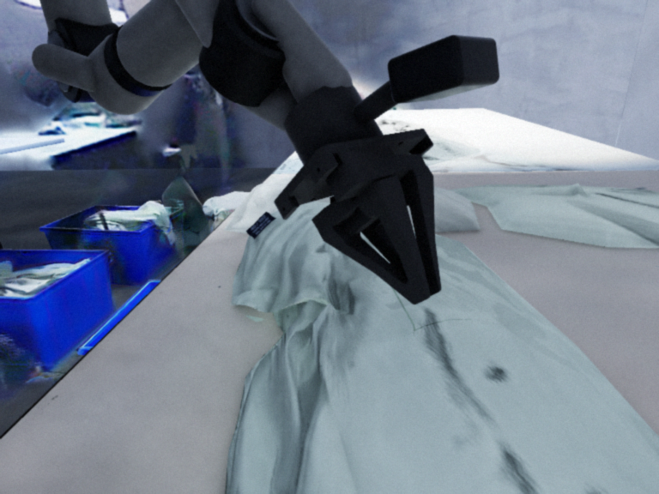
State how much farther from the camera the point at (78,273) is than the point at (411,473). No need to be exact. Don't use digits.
fifty-seven inches
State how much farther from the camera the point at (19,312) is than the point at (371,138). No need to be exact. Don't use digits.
fifty inches
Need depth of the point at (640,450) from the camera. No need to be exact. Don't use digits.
ten inches
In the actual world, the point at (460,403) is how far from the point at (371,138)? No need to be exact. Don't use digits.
seven inches
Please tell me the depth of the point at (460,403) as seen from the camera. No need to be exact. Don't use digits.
eleven inches
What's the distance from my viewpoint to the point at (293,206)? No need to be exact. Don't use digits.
ten inches
